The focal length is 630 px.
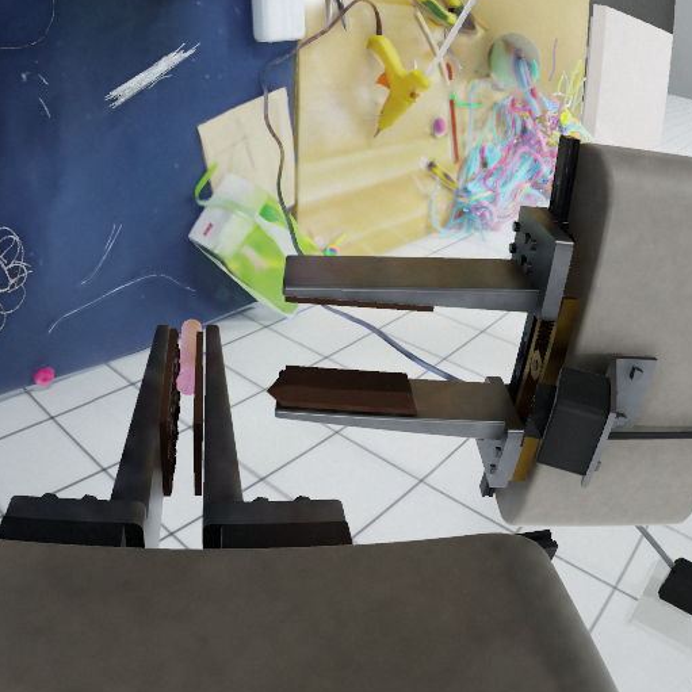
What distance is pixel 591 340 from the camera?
7.71 inches

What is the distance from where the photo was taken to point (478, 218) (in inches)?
46.06

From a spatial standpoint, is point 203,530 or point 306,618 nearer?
point 306,618

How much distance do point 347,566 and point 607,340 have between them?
0.437 ft

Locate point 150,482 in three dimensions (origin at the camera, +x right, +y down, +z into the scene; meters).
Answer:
(-0.040, 0.029, 0.125)

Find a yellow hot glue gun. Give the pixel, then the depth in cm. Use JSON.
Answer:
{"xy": [402, 87], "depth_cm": 81.3}

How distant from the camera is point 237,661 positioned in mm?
81

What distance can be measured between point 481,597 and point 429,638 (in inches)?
0.49

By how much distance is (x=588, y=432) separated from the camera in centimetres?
17.4

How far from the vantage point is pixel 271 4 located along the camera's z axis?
626 millimetres

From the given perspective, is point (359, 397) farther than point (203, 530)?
Yes

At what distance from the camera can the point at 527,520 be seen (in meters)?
0.235

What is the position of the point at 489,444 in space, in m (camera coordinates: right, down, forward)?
(0.056, 0.038, 0.237)

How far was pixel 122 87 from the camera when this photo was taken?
0.550m

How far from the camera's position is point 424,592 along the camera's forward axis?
9.7 centimetres

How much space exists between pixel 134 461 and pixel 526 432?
117 millimetres

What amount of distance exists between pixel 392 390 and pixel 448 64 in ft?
3.029
